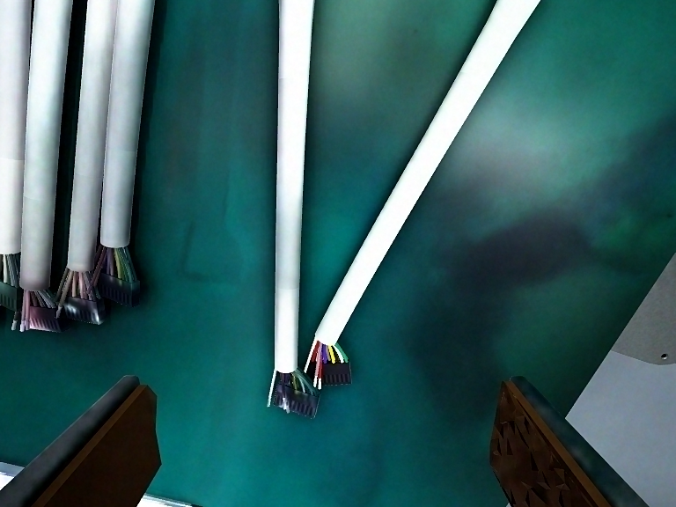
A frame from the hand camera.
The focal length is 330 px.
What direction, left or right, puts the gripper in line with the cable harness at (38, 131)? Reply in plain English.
Going by the photo, left.
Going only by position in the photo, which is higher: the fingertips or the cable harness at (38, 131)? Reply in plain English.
In the photo, the cable harness at (38, 131) appears higher than the fingertips.
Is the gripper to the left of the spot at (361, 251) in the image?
Yes
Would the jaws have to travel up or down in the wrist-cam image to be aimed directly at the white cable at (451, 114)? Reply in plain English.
Up in the wrist-cam view.
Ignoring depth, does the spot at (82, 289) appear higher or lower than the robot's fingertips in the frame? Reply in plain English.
In the frame, the spot at (82, 289) appears higher than the robot's fingertips.
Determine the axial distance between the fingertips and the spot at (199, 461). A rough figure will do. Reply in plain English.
Around 4 inches forward.
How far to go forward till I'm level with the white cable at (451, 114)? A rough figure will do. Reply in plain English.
3 inches or so.
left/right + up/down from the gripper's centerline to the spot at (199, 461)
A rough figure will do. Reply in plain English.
Correction is 3 inches left and 5 inches down.
